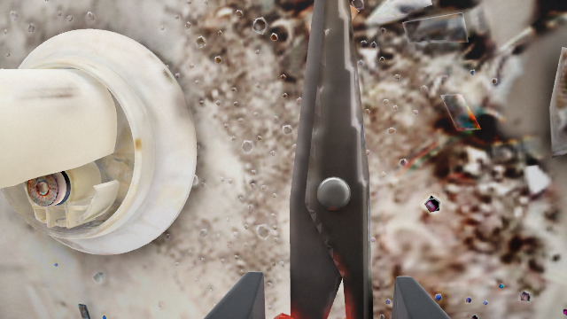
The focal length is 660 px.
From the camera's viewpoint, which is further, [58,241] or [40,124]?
[58,241]

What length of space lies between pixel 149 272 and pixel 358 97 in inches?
5.28

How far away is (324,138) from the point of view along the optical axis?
11.0 centimetres

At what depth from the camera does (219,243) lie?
0.693 ft

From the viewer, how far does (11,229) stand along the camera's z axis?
0.24 metres

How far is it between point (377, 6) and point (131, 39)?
76 millimetres

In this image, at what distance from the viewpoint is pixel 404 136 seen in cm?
18.8

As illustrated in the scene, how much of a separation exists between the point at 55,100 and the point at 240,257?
7.4 centimetres

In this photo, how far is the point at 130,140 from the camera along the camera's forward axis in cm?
20.1

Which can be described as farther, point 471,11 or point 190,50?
point 190,50

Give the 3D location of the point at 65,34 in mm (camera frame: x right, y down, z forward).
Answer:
(-69, -40, 211)

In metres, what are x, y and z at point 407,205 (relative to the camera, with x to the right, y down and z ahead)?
(0.035, 0.013, 0.190)

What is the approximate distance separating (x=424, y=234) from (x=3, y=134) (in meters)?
0.12

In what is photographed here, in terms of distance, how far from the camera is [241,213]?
20.7 centimetres

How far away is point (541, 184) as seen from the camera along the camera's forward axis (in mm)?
177

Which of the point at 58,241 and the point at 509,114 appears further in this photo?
the point at 58,241

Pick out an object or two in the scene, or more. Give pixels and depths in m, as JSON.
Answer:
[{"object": "orange handled scissors", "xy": [338, 196], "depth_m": 0.110}, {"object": "cream plastic component", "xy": [84, 126], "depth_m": 0.186}]

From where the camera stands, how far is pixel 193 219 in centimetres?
21.3
